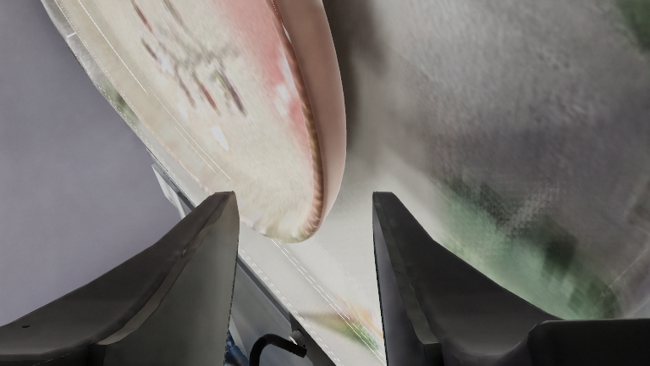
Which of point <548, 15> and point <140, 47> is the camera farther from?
point <140, 47>
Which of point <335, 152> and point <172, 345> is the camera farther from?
point <335, 152>
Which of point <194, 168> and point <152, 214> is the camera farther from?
point <152, 214>
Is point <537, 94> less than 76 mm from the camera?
no
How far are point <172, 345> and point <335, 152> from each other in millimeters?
69 mm
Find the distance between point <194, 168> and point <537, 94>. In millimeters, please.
191 mm
